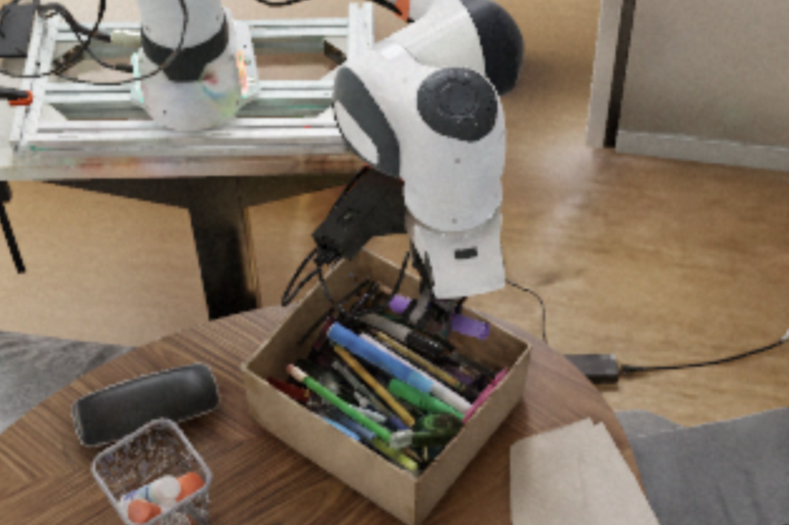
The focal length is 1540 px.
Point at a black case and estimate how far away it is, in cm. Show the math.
Pixel: (192, 383)
Endpoints: (75, 424), (215, 381)
Size in the image = √((215 − 75)² + (424 − 381)²) = 146 px
Real size ≈ 15.8 cm
Distance = focal length × real size ÷ size in the image = 1540 × 15.8 ÷ 146 = 166.7 cm
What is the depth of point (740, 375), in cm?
278.3
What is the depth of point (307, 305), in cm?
165.5
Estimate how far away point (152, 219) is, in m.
3.110
